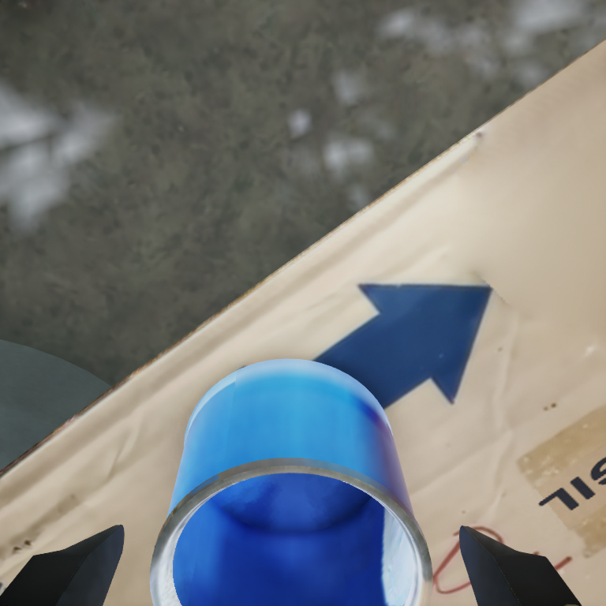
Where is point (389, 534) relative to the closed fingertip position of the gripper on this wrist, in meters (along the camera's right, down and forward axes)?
(0.029, 0.007, 0.010)

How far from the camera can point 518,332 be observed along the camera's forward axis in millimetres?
220

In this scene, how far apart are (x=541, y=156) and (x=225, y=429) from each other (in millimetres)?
115

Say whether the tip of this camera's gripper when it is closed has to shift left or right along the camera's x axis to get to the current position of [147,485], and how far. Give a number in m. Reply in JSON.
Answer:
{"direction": "left", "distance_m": 0.048}

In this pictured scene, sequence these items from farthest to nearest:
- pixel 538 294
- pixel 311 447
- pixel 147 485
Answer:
pixel 147 485, pixel 538 294, pixel 311 447

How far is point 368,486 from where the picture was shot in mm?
167

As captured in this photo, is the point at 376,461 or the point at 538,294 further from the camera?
the point at 538,294

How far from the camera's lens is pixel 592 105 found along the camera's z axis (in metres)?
0.197

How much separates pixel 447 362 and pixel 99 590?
117 millimetres

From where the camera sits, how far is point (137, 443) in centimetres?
23.2

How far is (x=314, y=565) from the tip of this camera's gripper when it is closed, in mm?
31

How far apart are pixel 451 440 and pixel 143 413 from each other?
0.099 metres

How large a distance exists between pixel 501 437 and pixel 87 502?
138mm

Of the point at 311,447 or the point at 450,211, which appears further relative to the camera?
the point at 450,211

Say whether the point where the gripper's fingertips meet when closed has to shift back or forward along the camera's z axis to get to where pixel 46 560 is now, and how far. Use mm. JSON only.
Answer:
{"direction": "back", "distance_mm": 46}

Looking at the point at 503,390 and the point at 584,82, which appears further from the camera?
the point at 503,390

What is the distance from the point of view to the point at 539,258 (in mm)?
212

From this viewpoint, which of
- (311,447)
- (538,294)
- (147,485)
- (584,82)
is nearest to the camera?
(311,447)

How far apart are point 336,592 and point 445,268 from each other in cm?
10.1

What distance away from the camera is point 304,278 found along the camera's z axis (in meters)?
0.213

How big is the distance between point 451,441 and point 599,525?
63 millimetres

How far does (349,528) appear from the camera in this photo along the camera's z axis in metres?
0.237

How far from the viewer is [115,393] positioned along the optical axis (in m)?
0.226

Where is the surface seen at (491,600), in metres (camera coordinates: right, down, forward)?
(0.043, 0.067, 0.162)

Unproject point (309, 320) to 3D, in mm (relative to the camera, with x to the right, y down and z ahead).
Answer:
(2, 5, 218)

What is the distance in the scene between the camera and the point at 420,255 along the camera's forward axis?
0.691 ft

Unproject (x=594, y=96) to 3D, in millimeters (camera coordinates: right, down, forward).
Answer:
(79, -56, 196)
